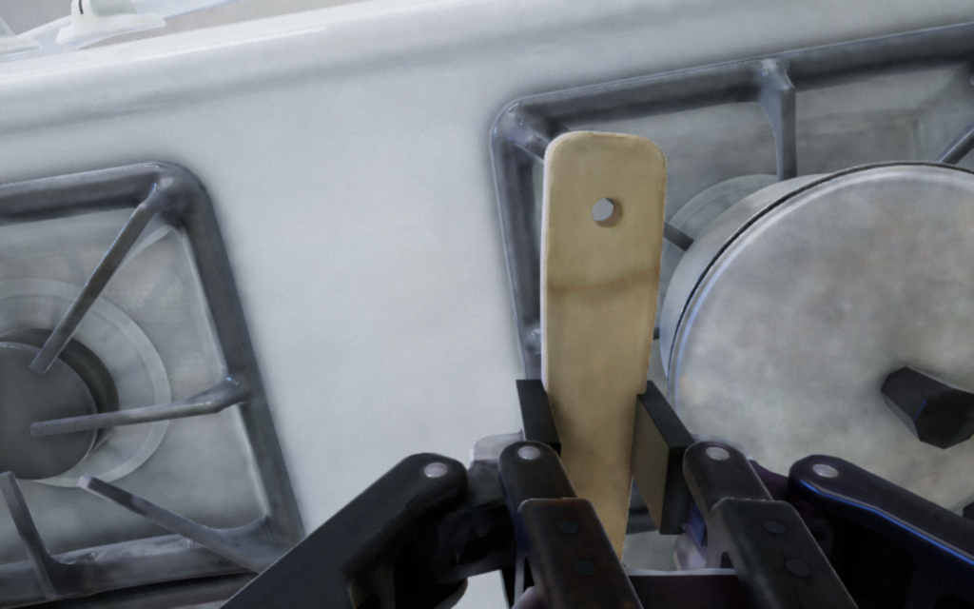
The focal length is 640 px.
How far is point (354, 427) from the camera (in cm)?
35.4
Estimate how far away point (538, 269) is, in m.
0.326
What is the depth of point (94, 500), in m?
0.397
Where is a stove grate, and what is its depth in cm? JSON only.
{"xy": [593, 105], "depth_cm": 29.8}
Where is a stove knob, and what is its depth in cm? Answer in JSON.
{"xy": [97, 13], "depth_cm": 33.3}
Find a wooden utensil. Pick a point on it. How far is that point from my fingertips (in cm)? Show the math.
Where the fingertips would meet: at (582, 412), depth ≈ 17.3 cm
Wooden utensil: at (607, 285), depth ≈ 15.2 cm
Ahead = object depth - fingertip depth = 15.2 - 17.3 = -2.1 cm
Right of the fingertips ≈ 0.3 cm
Down from the fingertips ≈ -3.3 cm
Total distance = sqrt(ahead^2 + right^2 + down^2) = sqrt((-2.1)^2 + 0.3^2 + (-3.3)^2) = 3.9 cm
